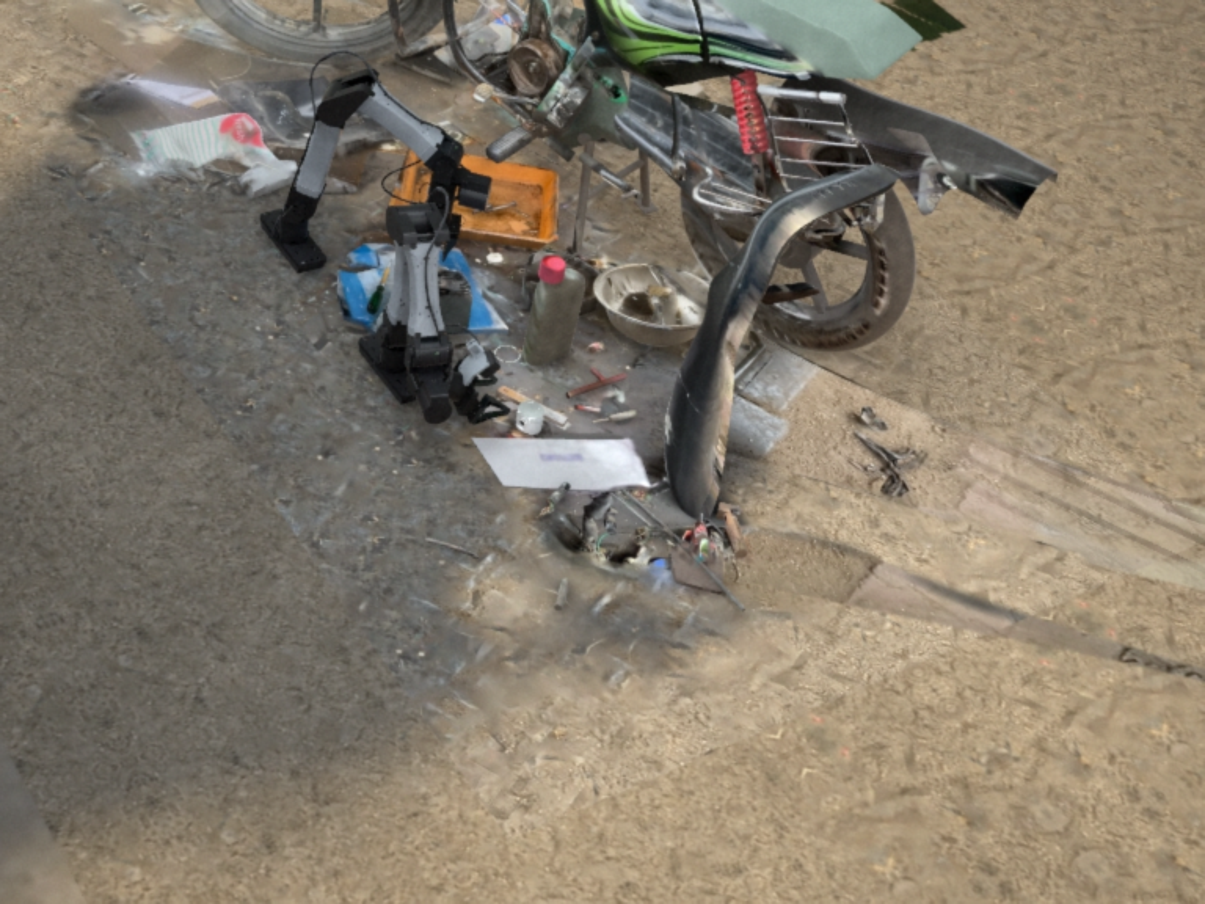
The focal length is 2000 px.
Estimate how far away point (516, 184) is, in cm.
467.0
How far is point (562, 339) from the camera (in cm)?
418.8
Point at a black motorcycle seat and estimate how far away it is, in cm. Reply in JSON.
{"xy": [686, 432], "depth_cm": 395.8}
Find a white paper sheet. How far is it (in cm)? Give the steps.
Position in the image: (556, 466)
Edges: (487, 463), (642, 465)
Span in the image = √((642 - 487)² + (465 - 463)²) = 155 px
True span ≈ 31.5 cm
Distance = focal length · true span / span in the image = 2000 · 31.5 / 155 = 406.5 cm
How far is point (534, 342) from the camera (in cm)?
415.3
